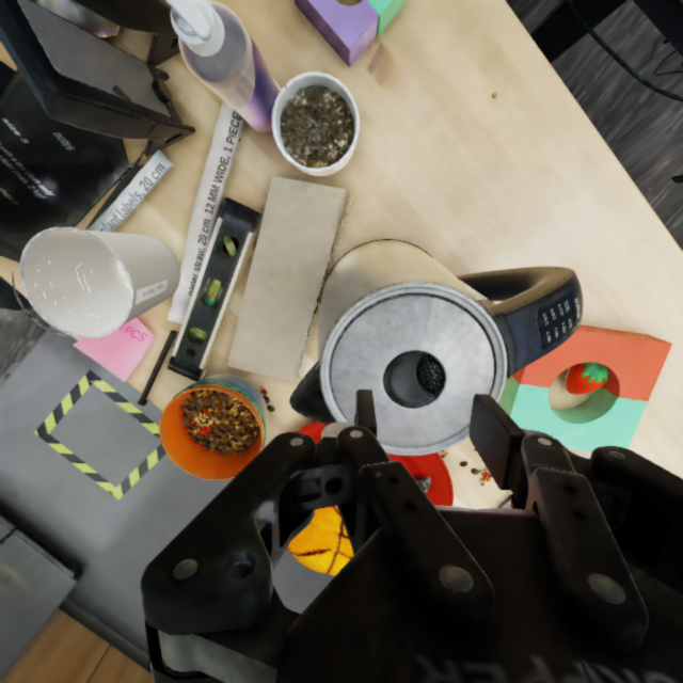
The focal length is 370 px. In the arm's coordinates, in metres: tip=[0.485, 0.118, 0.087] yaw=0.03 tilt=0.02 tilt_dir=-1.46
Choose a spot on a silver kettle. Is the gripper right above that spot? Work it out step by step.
Silver kettle: at (401, 328)
Where the gripper would land: (402, 361)
Error right in the picture ≈ -0.001 m
Error up in the picture ≈ 0.020 m
Picture right, in the arm's axes = (cos(yaw), sin(yaw)) = (cos(0.03), sin(0.03)) = (1.000, 0.030)
Picture up, in the arm's axes = (-sin(yaw), cos(yaw)) = (-0.030, 1.000)
Move = error right * picture right + error up * picture up = -0.001 * (1.000, 0.030) + 0.020 * (-0.030, 1.000) = (-0.002, 0.020) m
New position = tip + move = (0.485, 0.118) + (-0.002, 0.020) = (0.483, 0.138) m
Distance to move = sqrt((-0.002)^2 + 0.020^2) = 0.02010 m
Lined up (within 0.02 m)? 0.02010 >= 0.02, so no
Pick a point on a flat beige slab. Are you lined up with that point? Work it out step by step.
Flat beige slab: at (282, 343)
Where the gripper would land: (402, 361)
Error right in the picture ≈ -0.113 m
Error up in the picture ≈ -0.060 m (measured parallel to the ground, though from here the point appears above the landing spot)
Picture right, in the arm's axes = (cos(yaw), sin(yaw)) = (cos(0.03), sin(0.03)) = (1.000, 0.030)
Picture up, in the arm's axes = (-sin(yaw), cos(yaw)) = (-0.030, 1.000)
Move = error right * picture right + error up * picture up = -0.113 * (1.000, 0.030) + (-0.060) * (-0.030, 1.000) = (-0.111, -0.063) m
New position = tip + move = (0.485, 0.118) + (-0.111, -0.063) = (0.374, 0.055) m
Distance to move = sqrt((-0.111)^2 + (-0.063)^2) = 0.128 m
Lined up (within 0.02 m)? 0.128 >= 0.02, so no
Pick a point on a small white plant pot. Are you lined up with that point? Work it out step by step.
Small white plant pot: at (326, 111)
Where the gripper would land: (402, 361)
Error right in the picture ≈ -0.065 m
Error up in the picture ≈ 0.181 m
Picture right, in the arm's axes = (cos(yaw), sin(yaw)) = (cos(0.03), sin(0.03)) = (1.000, 0.030)
Picture up, in the arm's axes = (-sin(yaw), cos(yaw)) = (-0.030, 1.000)
Move = error right * picture right + error up * picture up = -0.065 * (1.000, 0.030) + 0.181 * (-0.030, 1.000) = (-0.070, 0.179) m
New position = tip + move = (0.485, 0.118) + (-0.070, 0.179) = (0.415, 0.297) m
Distance to move = sqrt((-0.070)^2 + 0.179^2) = 0.192 m
Lined up (within 0.02 m)? 0.192 >= 0.02, so no
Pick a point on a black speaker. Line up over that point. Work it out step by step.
Black speaker: at (64, 82)
Where the gripper would land: (402, 361)
Error right in the picture ≈ -0.227 m
Error up in the picture ≈ 0.161 m
Picture right, in the arm's axes = (cos(yaw), sin(yaw)) = (cos(0.03), sin(0.03)) = (1.000, 0.030)
Picture up, in the arm's axes = (-sin(yaw), cos(yaw)) = (-0.030, 1.000)
Move = error right * picture right + error up * picture up = -0.227 * (1.000, 0.030) + 0.161 * (-0.030, 1.000) = (-0.232, 0.154) m
New position = tip + move = (0.485, 0.118) + (-0.232, 0.154) = (0.253, 0.272) m
Distance to move = sqrt((-0.232)^2 + 0.154^2) = 0.278 m
Lined up to begin with (within 0.02 m)? 0.278 >= 0.02, so no
